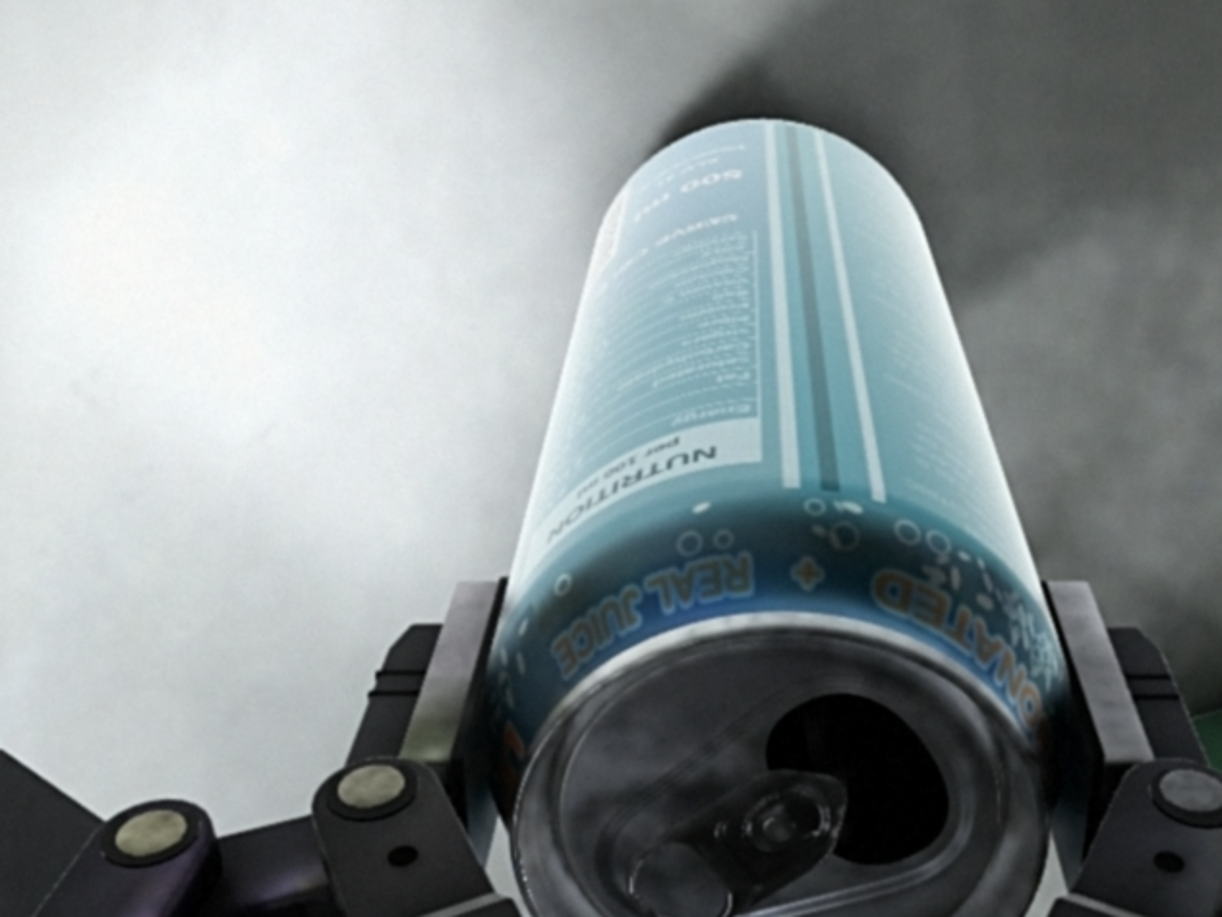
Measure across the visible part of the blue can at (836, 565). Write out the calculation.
Physical span ≈ 5.6 cm
Edge pixels: (512, 565), (1034, 565)
Span in pixels = 1034 - 512 = 522 px
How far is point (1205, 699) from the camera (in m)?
0.358
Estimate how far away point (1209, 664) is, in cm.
35.3
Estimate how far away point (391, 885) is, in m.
0.131
